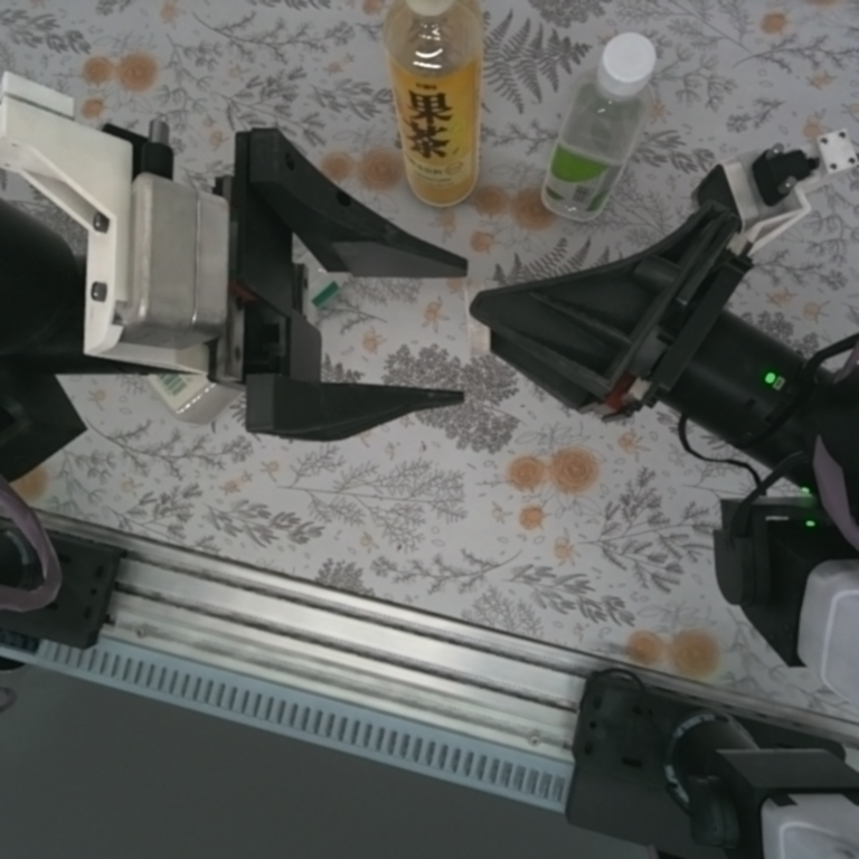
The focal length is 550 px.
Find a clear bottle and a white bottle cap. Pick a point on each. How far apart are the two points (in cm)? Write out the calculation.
Clear bottle: pixel (598, 166), depth ≈ 40.4 cm
White bottle cap: pixel (622, 52), depth ≈ 33.5 cm
Gap in the image plane ≈ 3.7 cm
Depth gap = 40.4 − 33.5 = 6.9 cm
Total distance = √(gap in the image plane² + depth gap²) = √(3.7² + 6.9²) = 7.8 cm
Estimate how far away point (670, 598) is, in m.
0.464
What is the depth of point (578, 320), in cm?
26.1
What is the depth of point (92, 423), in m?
0.507
